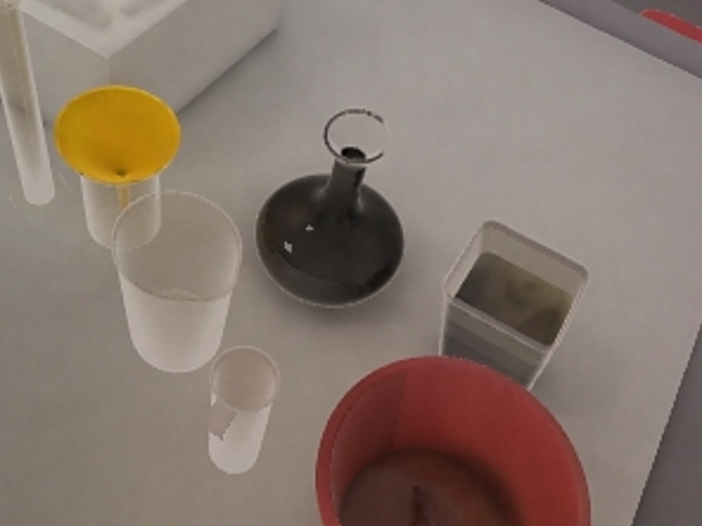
(1) Compute the depth of the clear plastic cup at (x=233, y=451) in camera coordinates. I need it in meters. Number only.
Solution: 0.669
(2) Please report the distance between the lens and the dark round glass flask at (x=342, y=261). I need it in meters. Number only.
Solution: 0.776
(3) depth of the yellow plastic funnel at (x=136, y=152)
I need it in meters. Number only.
Solution: 0.783
(4) How far apart, point to point, are the dark round glass flask at (x=342, y=261) and the large plastic beaker at (x=171, y=233), in meters? Number only.
Solution: 0.162
(5) What's the camera depth reading for the large plastic beaker at (x=171, y=233), in meters? Number only.
Solution: 0.740
